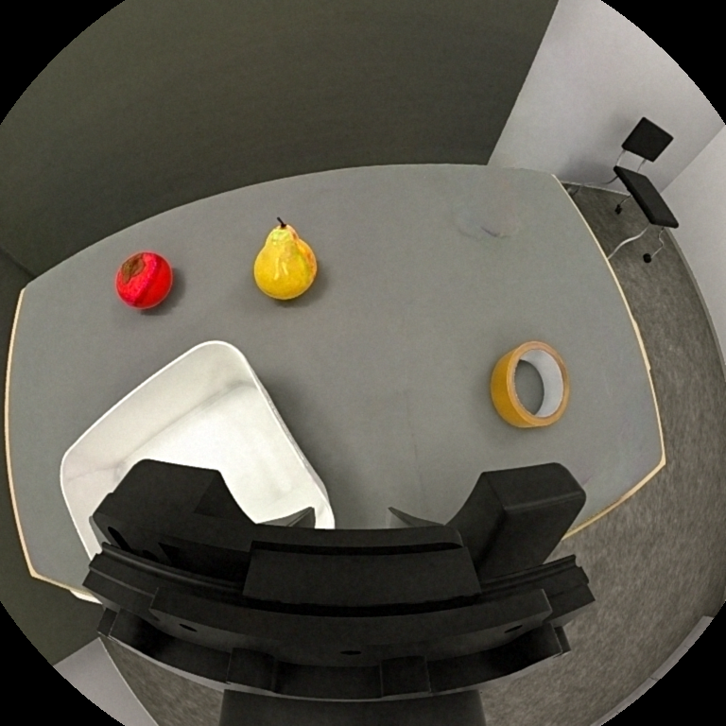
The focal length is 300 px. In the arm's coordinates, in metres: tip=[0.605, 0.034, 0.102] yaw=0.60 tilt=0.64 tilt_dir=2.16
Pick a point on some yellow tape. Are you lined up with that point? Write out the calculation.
Yellow tape: at (555, 404)
Going straight down, the gripper lands at: (349, 476)
Gap right in the picture ≈ 0.240 m
Gap up in the picture ≈ 0.071 m
Picture right, in the arm's axes = (cos(yaw), sin(yaw)) = (cos(0.60), sin(0.60)) = (0.825, 0.565)
Picture up, in the arm's axes = (-sin(yaw), cos(yaw)) = (-0.565, 0.825)
Move = gap right × picture right + gap up × picture up = 0.240 × (0.825, 0.565) + 0.071 × (-0.565, 0.825) = (0.158, 0.194) m
Target = tip + move = (0.605, 0.034) + (0.158, 0.194) = (0.763, 0.228) m
Distance to move = √(0.158² + 0.194²) = 0.250 m
Lined up (within 0.02 m)? 0.250 ≥ 0.02, so no
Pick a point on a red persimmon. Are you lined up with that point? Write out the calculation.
Red persimmon: at (149, 286)
Going straight down, the gripper lands at: (349, 476)
Gap right in the picture ≈ -0.253 m
Gap up in the picture ≈ 0.207 m
Picture right, in the arm's axes = (cos(yaw), sin(yaw)) = (cos(0.60), sin(0.60)) = (0.825, 0.565)
Picture up, in the arm's axes = (-sin(yaw), cos(yaw)) = (-0.565, 0.825)
Move = gap right × picture right + gap up × picture up = -0.253 × (0.825, 0.565) + 0.207 × (-0.565, 0.825) = (-0.326, 0.028) m
Target = tip + move = (0.605, 0.034) + (-0.326, 0.028) = (0.279, 0.062) m
Distance to move = √((-0.326)² + 0.028²) = 0.327 m
Lined up (within 0.02 m)? 0.327 ≥ 0.02, so no
